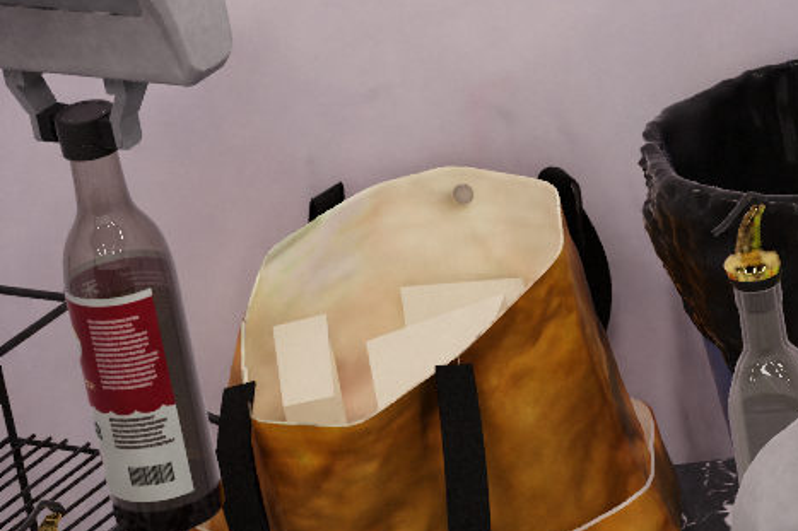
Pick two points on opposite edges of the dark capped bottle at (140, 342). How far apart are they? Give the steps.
Physical span: about 6.3 cm
Edges: (78, 357), (189, 332)
Span in the image = sqrt((189 - 78)^2 + (357 - 332)^2) = 114 px
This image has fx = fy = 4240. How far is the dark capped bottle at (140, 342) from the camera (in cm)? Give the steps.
Depth = focal length * physical span / span in the image = 4240 * 6.3 / 114 = 234.3 cm
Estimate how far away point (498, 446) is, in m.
2.61
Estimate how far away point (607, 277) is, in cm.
277.6
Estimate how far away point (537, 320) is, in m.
2.61
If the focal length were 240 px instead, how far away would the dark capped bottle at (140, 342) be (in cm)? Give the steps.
Depth = focal length * physical span / span in the image = 240 * 6.3 / 114 = 13.3 cm
